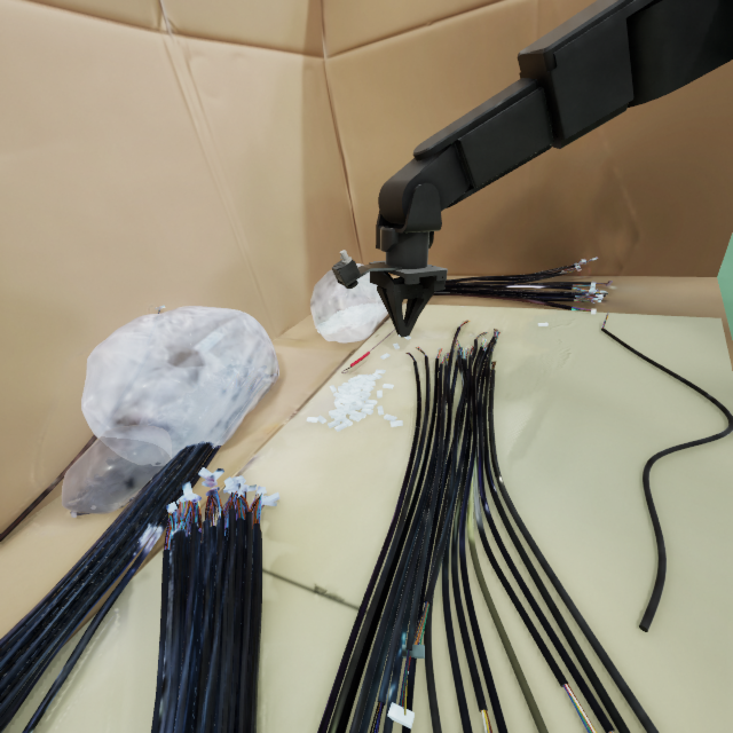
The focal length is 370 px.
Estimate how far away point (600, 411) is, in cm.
40.4
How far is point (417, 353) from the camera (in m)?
0.571
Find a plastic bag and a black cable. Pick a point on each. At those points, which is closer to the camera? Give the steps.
Plastic bag: pixel (162, 372), depth ≈ 38.5 cm
Black cable: pixel (660, 582), depth ≈ 24.7 cm
Depths: 24.7 < 38.5
Closer: black cable
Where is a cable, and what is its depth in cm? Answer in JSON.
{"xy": [529, 540], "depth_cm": 28.4}
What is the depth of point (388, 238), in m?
0.471
